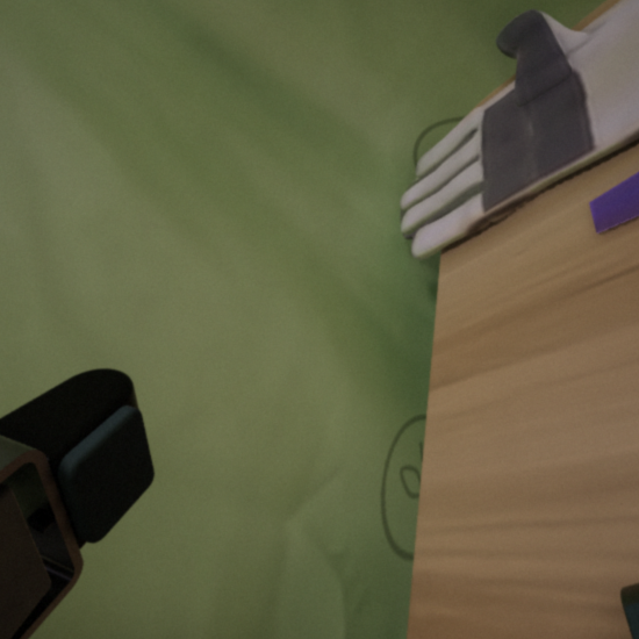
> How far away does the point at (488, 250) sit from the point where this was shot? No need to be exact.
33 cm.
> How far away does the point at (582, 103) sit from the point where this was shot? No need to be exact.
30 cm.
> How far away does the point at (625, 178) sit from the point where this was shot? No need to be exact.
26 cm.
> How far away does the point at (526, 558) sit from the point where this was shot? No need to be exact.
22 cm.
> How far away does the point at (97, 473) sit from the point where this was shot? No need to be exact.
9 cm.
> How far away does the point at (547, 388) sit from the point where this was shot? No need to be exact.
24 cm.
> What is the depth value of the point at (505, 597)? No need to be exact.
22 cm.
